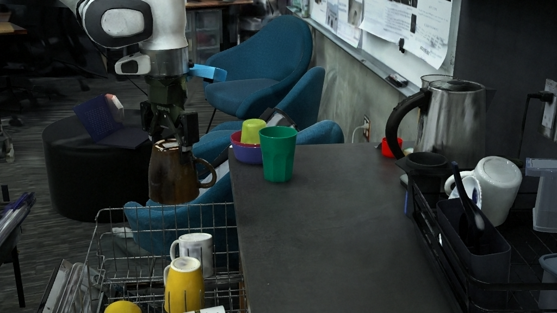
(1) Compute the depth of the silver electric kettle at (458, 132) in camera coordinates. (Unit: metres)
Solution: approx. 1.20m
(2) Please give distance of the green cup at (278, 170) from the silver electric kettle at (458, 132). (Unit: metres)
Solution: approx. 0.40m
(3) Can you measure the dishwasher rack at (140, 283) to the point at (164, 222) in metres?
Solution: approx. 0.36m
(4) depth from camera for the brown mug at (166, 182)
(Unit: metres)
Solution: approx. 1.13m
(5) Tell me how far into the scene the dishwasher rack at (140, 283) sits, measured from the camera. (Unit: metres)
Solution: approx. 1.53m
(6) Between the brown mug at (166, 182) and the point at (415, 141), what's the distance in metres?
Solution: approx. 0.53m
(7) Straight-line distance, the point at (149, 154) to the black dish rack at (550, 287) in metres?
Solution: approx. 2.52m
(8) Say the depth of the point at (164, 222). (Unit: metres)
Solution: approx. 1.87m
